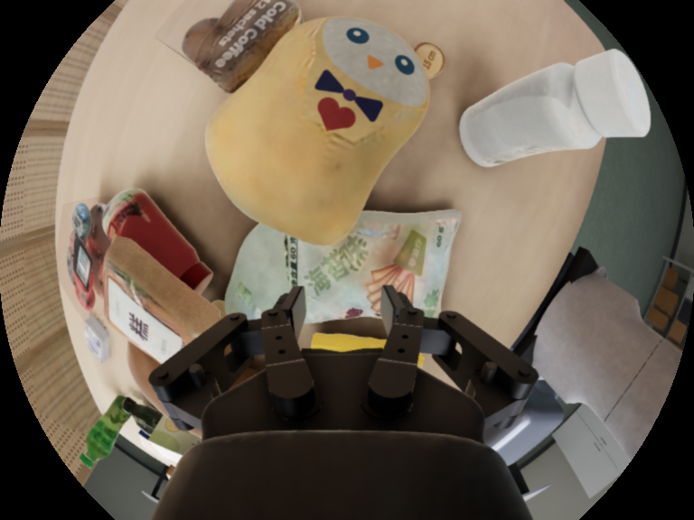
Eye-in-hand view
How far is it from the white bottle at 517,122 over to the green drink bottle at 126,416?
Approximately 69.3 centimetres.
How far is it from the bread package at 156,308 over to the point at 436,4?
Approximately 34.2 centimetres.
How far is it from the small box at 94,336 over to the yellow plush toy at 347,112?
Approximately 45.7 centimetres.
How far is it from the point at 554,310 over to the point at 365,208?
Approximately 24.4 centimetres.
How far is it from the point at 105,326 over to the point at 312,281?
Approximately 37.3 centimetres.
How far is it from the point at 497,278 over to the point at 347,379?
Approximately 20.3 centimetres.
